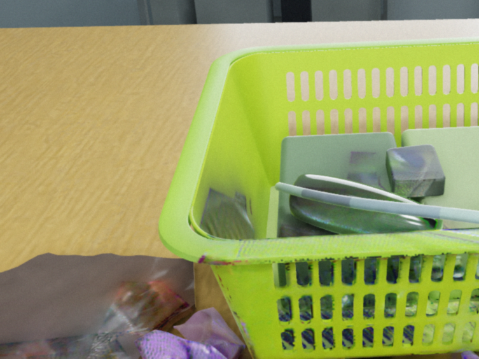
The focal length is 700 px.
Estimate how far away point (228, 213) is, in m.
0.301
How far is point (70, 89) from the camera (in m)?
0.553
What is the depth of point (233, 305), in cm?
26.3
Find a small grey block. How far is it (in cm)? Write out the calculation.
Location: (417, 176)
Endpoints: (388, 175), (442, 169)
Size in pixels = √((442 - 388)² + (175 - 169)²) = 54 px
Actual size ≈ 2.5 cm
Distance from the camera = focal length · actual size / size in pixels = 700 · 2.5 / 54 = 32.4 cm
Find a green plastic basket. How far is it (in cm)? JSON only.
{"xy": [242, 88], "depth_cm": 38.5}
